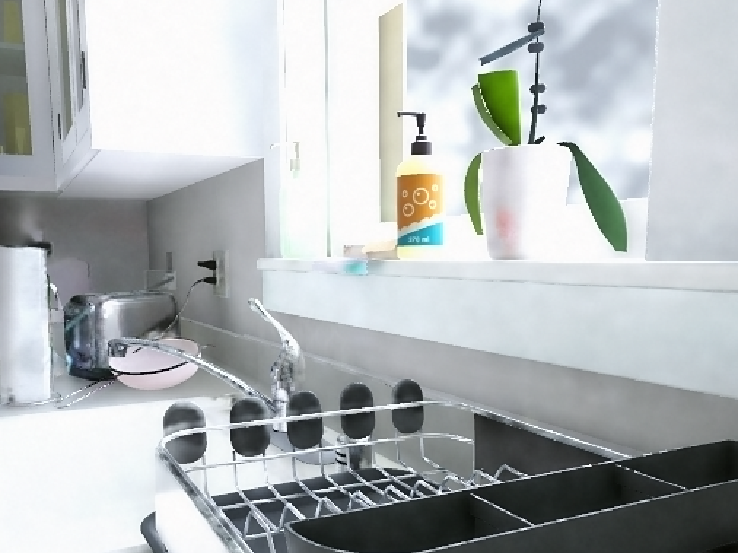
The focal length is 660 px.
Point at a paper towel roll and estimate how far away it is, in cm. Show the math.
Location: (25, 350)
Endpoints: (3, 245), (3, 402)
Size in the image = 402 - 245 = 157 px
Physical size ≈ 28.7 cm
Depth = focal length * physical size / size in the image = 660 * 28.7 / 157 = 120.6 cm
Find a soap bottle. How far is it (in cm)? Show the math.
Location: (419, 184)
Endpoints: (397, 185), (446, 185)
Size in the image = 446 - 397 = 49 px
Physical size ≈ 6.0 cm
Depth = focal length * physical size / size in the image = 660 * 6.0 / 49 = 80.8 cm
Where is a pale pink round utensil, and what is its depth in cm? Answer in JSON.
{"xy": [161, 372], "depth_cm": 130.8}
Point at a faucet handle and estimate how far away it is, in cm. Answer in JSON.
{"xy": [290, 364], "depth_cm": 90.9}
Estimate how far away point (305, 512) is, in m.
0.641
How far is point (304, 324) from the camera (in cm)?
118.4
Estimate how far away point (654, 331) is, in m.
0.525
